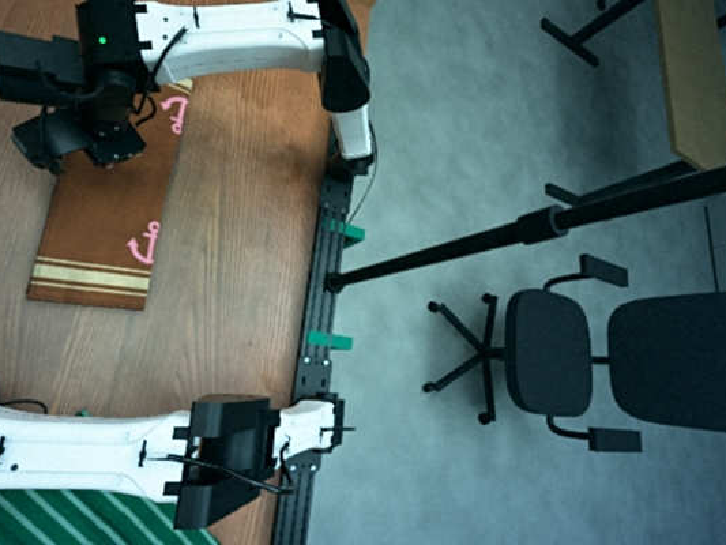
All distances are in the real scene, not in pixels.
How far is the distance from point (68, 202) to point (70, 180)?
3.7 cm

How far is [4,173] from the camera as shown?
1.996ft

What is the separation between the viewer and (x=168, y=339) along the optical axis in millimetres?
682

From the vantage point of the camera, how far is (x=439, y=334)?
1.94m

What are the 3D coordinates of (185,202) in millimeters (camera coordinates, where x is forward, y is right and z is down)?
(738, -325, -128)

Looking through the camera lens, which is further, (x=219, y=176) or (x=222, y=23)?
(x=219, y=176)

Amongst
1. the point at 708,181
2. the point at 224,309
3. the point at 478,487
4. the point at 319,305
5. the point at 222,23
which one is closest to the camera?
the point at 708,181

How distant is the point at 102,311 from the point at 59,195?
19.4 cm

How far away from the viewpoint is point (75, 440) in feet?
0.97

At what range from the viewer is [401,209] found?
1964mm

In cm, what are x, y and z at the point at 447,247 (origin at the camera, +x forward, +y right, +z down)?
(53.0, 10.9, -3.3)

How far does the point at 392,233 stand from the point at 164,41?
1.55m

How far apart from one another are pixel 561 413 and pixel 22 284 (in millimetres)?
1665

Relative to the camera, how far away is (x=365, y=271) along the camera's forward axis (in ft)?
2.28

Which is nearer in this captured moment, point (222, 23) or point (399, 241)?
point (222, 23)

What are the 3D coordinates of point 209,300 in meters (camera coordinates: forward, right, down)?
(0.728, -0.278, 0.050)

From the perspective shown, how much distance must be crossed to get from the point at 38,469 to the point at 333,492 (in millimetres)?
1435

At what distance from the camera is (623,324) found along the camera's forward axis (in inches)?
63.63

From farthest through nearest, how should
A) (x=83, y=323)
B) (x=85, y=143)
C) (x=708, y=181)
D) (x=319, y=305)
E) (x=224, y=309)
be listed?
(x=319, y=305) → (x=224, y=309) → (x=83, y=323) → (x=85, y=143) → (x=708, y=181)

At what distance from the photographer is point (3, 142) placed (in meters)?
0.61

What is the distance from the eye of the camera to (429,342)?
74.96 inches

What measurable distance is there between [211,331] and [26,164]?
0.39m

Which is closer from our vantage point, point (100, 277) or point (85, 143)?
point (85, 143)
